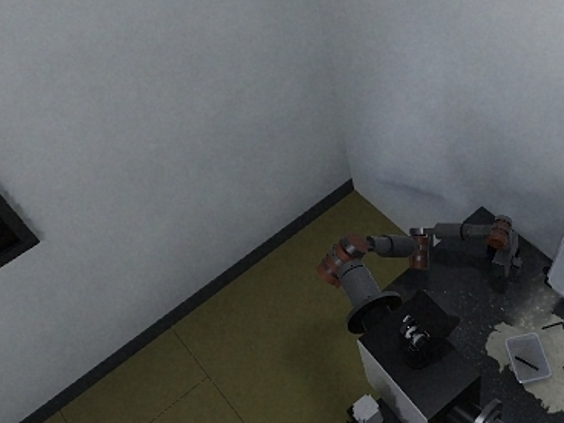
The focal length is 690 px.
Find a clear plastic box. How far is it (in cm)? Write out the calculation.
Pixel: (523, 342)
Opposite edges: (520, 335), (535, 379)
Size in pixels = √((535 − 520)² + (379 − 335)²) = 46 px
Physical size ≈ 15.1 cm
Depth = focal length × physical size / size in pixels = 690 × 15.1 / 46 = 226.5 cm
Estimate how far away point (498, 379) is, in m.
2.359
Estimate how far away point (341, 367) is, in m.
3.231
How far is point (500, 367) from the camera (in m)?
2.386
